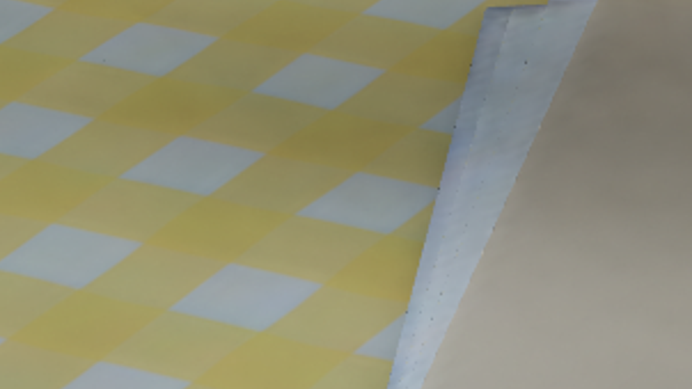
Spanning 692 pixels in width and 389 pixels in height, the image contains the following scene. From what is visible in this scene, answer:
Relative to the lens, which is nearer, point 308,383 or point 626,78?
point 308,383

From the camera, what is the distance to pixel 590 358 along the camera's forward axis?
1076mm

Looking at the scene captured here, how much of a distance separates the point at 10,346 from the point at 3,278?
3.7 centimetres

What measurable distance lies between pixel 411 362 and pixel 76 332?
91 mm

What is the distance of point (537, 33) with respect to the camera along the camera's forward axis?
1240 millimetres

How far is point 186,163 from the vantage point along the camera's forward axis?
3.963ft

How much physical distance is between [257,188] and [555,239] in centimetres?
9.4

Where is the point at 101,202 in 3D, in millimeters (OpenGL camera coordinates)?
(-61, -2, -1193)

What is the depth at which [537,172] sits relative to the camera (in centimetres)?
116.5

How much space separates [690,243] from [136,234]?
0.144m

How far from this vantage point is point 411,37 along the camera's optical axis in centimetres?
126.3

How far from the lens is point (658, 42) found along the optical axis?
1226 millimetres

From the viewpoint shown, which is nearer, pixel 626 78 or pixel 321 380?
pixel 321 380

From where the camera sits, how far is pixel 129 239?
1172 mm

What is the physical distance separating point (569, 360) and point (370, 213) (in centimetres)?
11.0

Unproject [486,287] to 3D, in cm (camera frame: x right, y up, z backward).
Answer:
(3.3, -2.2, -111.3)

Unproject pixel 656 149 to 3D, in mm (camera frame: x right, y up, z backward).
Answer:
(77, 11, -1169)

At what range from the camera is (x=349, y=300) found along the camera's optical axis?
1.130 metres

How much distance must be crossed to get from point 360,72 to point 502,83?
0.048m

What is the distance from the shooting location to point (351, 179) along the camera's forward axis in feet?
3.902
